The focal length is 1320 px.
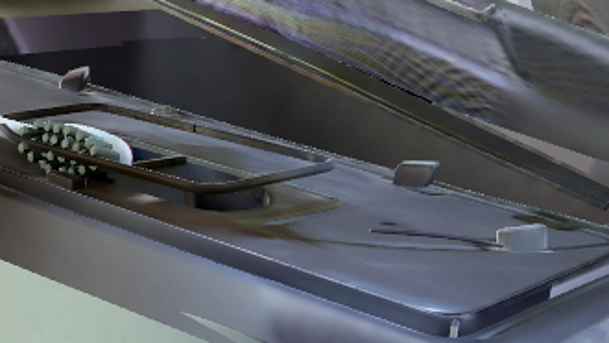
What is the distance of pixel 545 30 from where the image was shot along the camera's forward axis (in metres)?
0.391

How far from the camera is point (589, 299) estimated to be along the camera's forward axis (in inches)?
12.56

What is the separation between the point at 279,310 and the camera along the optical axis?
0.302m

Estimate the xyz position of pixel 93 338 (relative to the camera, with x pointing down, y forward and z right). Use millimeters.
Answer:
(43, 338, -55)

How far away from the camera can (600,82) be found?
0.386 meters

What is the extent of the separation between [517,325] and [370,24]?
16.8 centimetres

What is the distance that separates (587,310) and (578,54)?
0.333 feet

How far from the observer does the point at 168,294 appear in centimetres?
32.0

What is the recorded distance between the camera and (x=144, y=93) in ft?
2.386

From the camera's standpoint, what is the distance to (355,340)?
290mm

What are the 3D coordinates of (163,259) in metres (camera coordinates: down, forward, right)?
(0.021, 0.321, -0.034)

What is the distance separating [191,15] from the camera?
0.511 m

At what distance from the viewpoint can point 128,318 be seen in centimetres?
32.9

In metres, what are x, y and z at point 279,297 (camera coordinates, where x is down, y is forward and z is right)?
(0.029, 0.302, -0.006)
